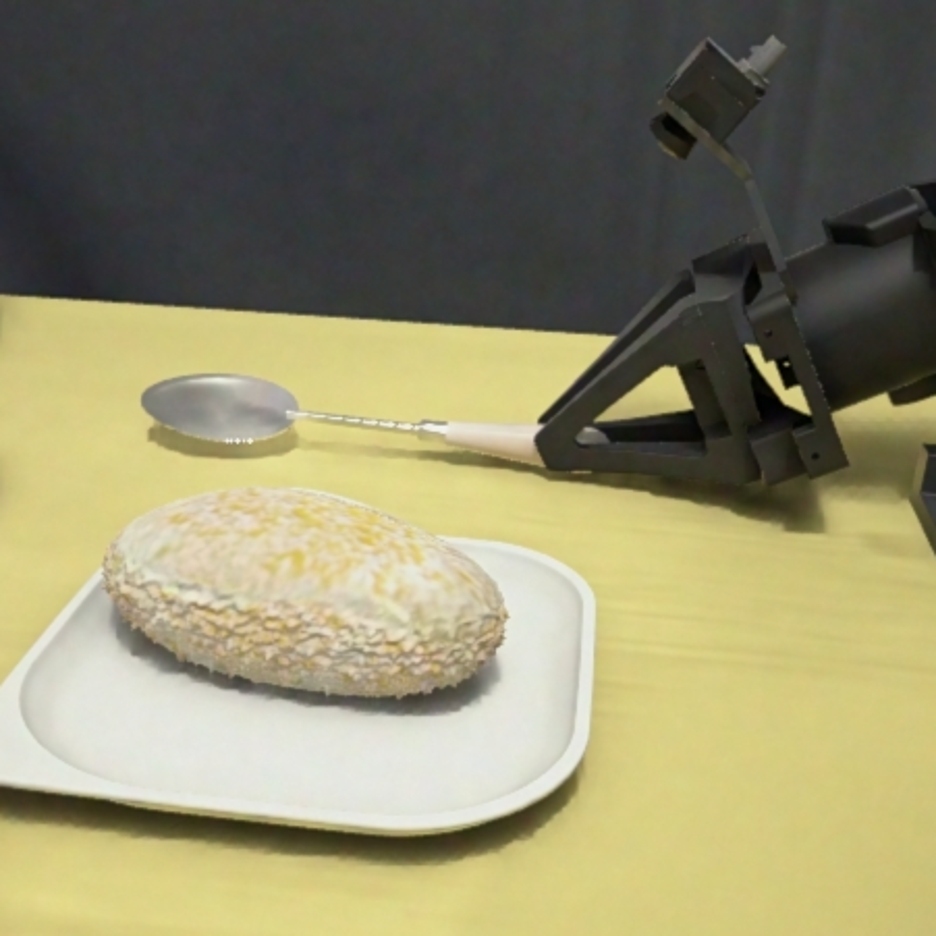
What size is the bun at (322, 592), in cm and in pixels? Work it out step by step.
True size ≈ 10.7 cm
Endpoints: (106, 555), (504, 623)
Size in the image = √((504 − 106)² + (623 − 555)²) = 404 px
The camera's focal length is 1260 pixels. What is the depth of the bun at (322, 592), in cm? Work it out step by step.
Distance from the camera = focal length × true size / size in the image = 1260 × 10.7 / 404 = 33.4 cm
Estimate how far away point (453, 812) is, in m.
0.273
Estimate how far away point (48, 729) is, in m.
0.309
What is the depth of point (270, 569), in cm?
31.5
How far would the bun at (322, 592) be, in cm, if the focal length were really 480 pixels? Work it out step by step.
Distance from the camera = focal length × true size / size in the image = 480 × 10.7 / 404 = 12.7 cm
